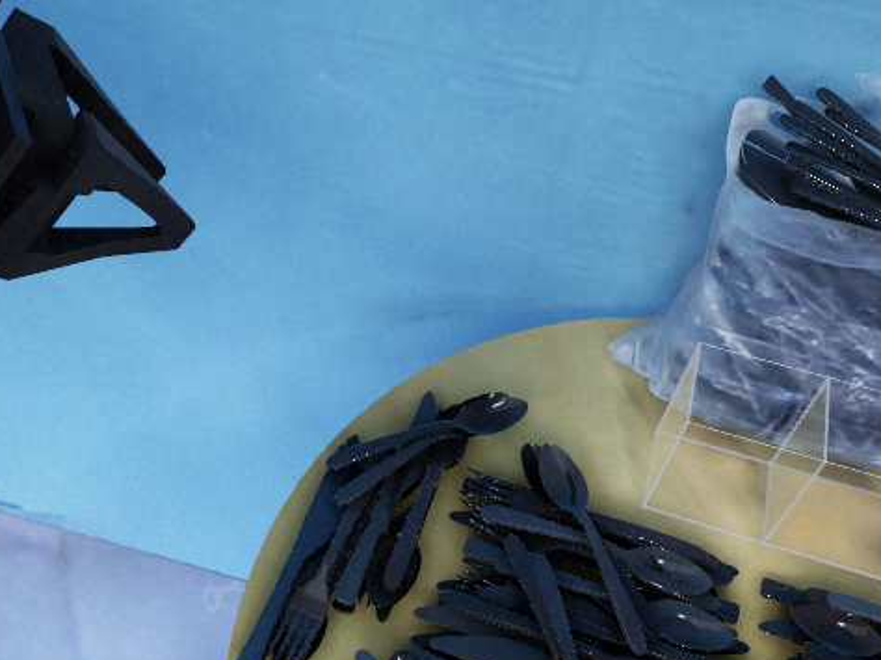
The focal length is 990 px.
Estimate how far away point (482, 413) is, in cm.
65.6
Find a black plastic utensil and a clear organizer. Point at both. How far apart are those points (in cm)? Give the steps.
Black plastic utensil: pixel (584, 605), depth ≈ 57.9 cm
Clear organizer: pixel (859, 450), depth ≈ 62.2 cm
Difference in the image plane ≈ 20.2 cm
Depth difference = 62.2 - 57.9 = 4.3 cm
Straight-line distance = sqrt(difference in the image plane^2 + depth difference^2) = sqrt(20.2^2 + 4.3^2) = 20.7 cm
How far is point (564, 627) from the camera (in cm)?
55.2
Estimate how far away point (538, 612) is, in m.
0.561
